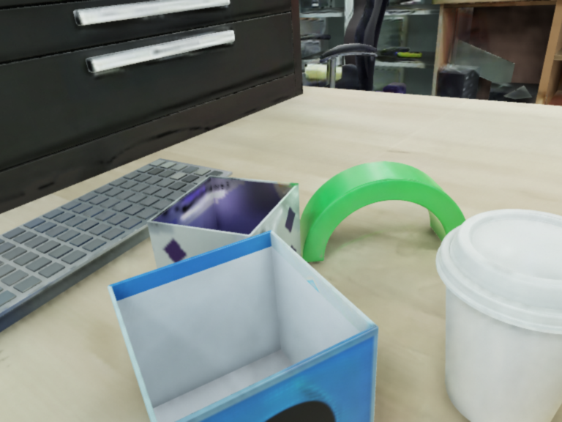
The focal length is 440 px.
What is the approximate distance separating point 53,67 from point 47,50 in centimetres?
1.9

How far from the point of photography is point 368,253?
0.380m

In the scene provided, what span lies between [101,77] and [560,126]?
62.7 cm

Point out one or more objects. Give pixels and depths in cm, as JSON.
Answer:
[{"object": "green arch block", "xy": [349, 186], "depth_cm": 34.9}]

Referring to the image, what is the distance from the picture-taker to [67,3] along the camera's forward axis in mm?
497

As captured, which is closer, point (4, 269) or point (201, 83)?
point (4, 269)

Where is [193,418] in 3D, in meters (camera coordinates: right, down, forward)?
(-0.029, 0.068, 0.143)

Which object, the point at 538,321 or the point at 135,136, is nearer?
the point at 538,321

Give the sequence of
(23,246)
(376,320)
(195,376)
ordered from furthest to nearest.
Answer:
(23,246)
(376,320)
(195,376)

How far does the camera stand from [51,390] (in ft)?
0.886

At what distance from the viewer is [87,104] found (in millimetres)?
544

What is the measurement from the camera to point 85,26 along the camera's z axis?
51.9 cm

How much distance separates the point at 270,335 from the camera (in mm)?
276

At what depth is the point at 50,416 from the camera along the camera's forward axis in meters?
0.253

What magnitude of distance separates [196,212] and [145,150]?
32.4cm

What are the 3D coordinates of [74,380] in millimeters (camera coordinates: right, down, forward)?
(-132, 108, 276)

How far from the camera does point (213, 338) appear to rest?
0.831 ft

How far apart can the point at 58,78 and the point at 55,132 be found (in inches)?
2.48
